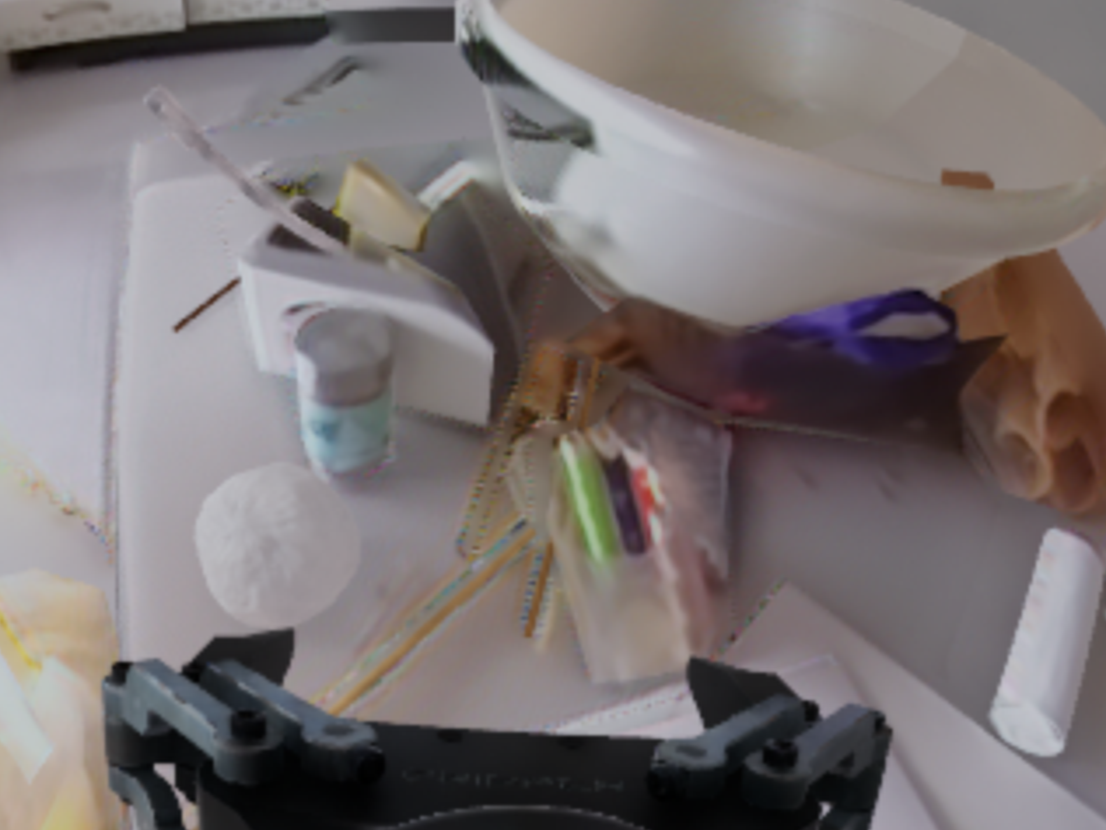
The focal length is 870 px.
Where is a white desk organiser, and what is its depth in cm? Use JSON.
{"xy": [446, 376], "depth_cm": 42.0}
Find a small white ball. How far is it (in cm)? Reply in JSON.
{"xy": [281, 576], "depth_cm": 32.4}
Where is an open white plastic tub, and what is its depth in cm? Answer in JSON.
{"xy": [712, 78], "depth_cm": 66.3}
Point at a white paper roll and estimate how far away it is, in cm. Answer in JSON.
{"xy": [1034, 681], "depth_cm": 33.6}
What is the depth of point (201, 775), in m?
0.114
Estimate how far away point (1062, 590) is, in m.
0.372
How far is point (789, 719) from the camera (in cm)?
14.2
